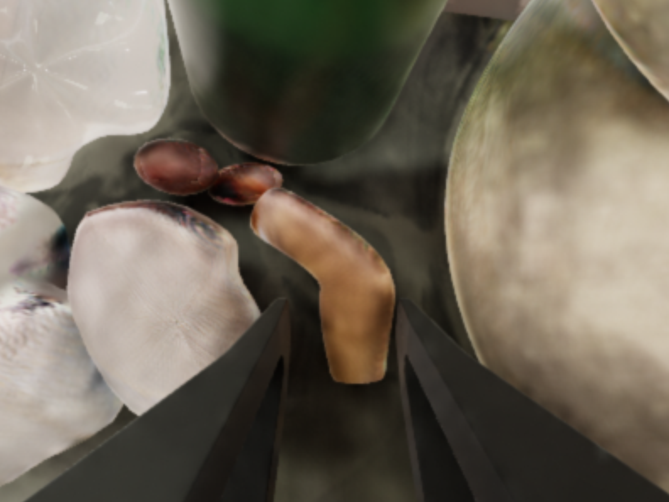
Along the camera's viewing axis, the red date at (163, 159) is 11.4cm out.
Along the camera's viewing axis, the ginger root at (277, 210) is 11.6cm out.
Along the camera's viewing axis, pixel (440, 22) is 15.6cm out.
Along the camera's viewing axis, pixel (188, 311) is 9.2cm out.
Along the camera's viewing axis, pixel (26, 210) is 9.5cm out.
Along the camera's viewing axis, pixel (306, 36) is 7.3cm out.
